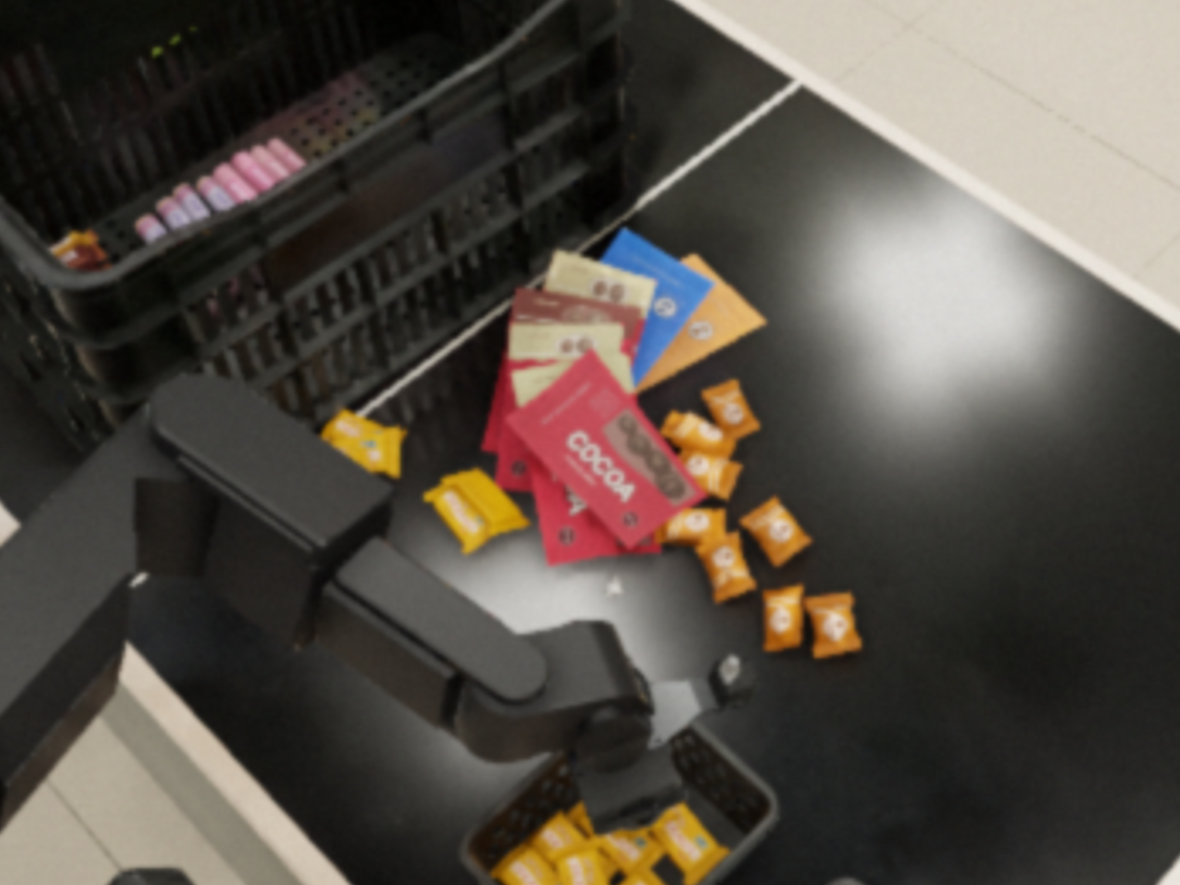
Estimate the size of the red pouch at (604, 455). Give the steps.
True size ~ 15.4 cm
Endpoints: (549, 384), (659, 525)
Size in the image = sqrt((659 - 549)**2 + (525 - 384)**2) = 179 px
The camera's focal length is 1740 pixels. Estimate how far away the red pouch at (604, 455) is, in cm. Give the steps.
Distance = focal length * true size / size in the image = 1740 * 15.4 / 179 = 149.7 cm
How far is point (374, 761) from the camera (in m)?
1.377
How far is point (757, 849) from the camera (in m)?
1.326
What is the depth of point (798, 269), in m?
1.679
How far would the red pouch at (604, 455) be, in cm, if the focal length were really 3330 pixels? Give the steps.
Distance = focal length * true size / size in the image = 3330 * 15.4 / 179 = 286.5 cm
